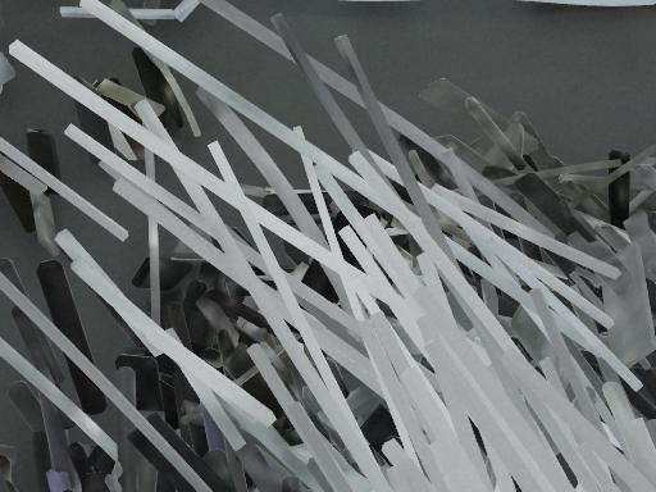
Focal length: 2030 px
Q: please estimate depth for point <12, 451>
A: Point <12, 451> appears at a camera distance of 59 cm.
Q: How long would a straight line from point <91, 133> to point <126, 14> be?
A: Taking depth into account, point <91, 133> and point <126, 14> are 5 cm apart.
Q: What depth does the camera see point <255, 313> at?
A: The photo places point <255, 313> at a depth of 56 cm.
Q: More than 100 cm between the camera and point <290, 253>?
A: No
Q: Can you tell how far point <455, 483> is from the camera?
A: Point <455, 483> is at a depth of 40 cm.
Q: How far back from the lens is point <126, 14>?
A: Point <126, 14> appears at a camera distance of 65 cm.
Q: What's the camera's distance to point <91, 133>?
A: The depth of point <91, 133> is 68 cm.
